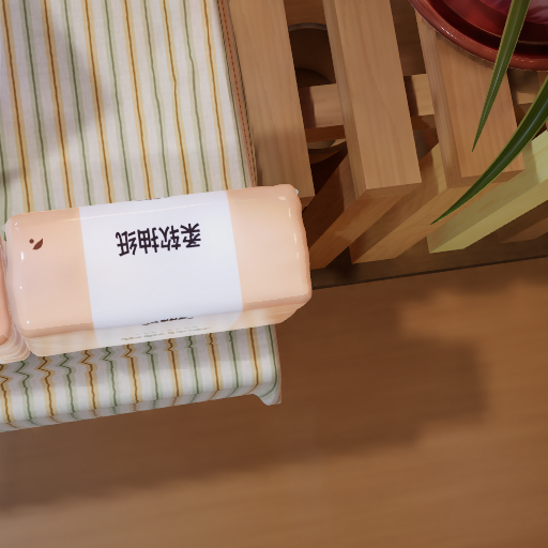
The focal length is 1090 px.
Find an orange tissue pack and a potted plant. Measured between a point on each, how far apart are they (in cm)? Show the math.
Orange tissue pack: pixel (261, 261), depth: about 40.7 cm
Potted plant: pixel (523, 11), depth: about 37.3 cm
Offset in the image plane: about 12.4 cm
Depth offset = 40.7 - 37.3 = 3.4 cm
Total distance = sqrt(offset in the image plane^2 + depth offset^2) = sqrt(12.4^2 + 3.4^2) = 12.9 cm
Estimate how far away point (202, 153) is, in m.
0.500
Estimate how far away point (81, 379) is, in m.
0.478
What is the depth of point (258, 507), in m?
0.780
